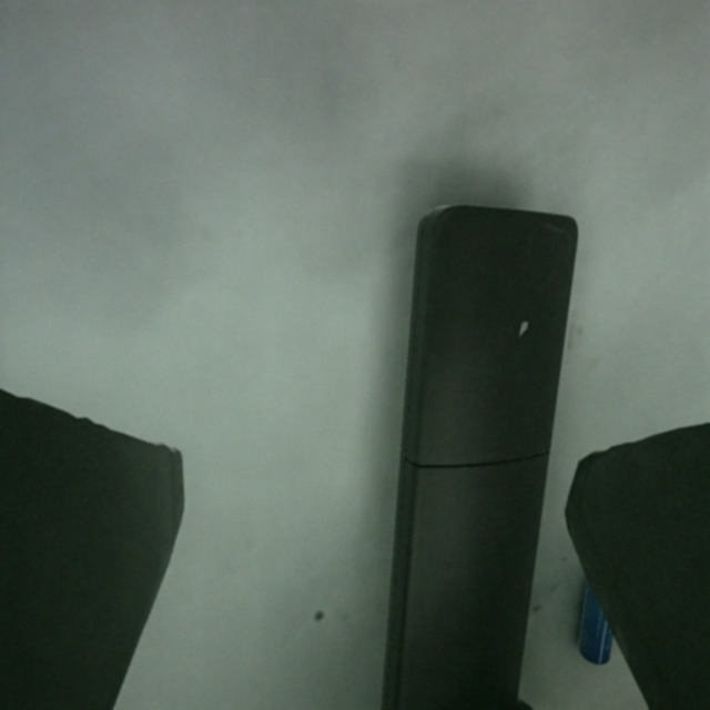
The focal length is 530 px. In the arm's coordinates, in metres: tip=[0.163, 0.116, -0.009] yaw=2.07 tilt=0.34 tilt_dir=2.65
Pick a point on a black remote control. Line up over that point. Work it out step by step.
Black remote control: pixel (466, 616)
Going straight down, the gripper lands at: (295, 345)
Gap right in the picture ~ 0.034 m
Gap up in the picture ~ -0.062 m
Picture right, in the arm's axes = (cos(yaw), sin(yaw)) = (cos(2.07), sin(2.07)) = (-0.479, 0.878)
Picture up, in the arm's axes = (-sin(yaw), cos(yaw)) = (-0.878, -0.479)
Move = gap right * picture right + gap up * picture up = 0.034 * (-0.479, 0.878) + (-0.062) * (-0.878, -0.479) = (0.038, 0.060) m
Target = tip + move = (0.163, 0.116) + (0.038, 0.060) = (0.201, 0.176) m
Distance to move = sqrt(0.038**2 + 0.060**2) = 0.071 m
Lined up to begin with (within 0.02 m)? 0.071 >= 0.02, so no
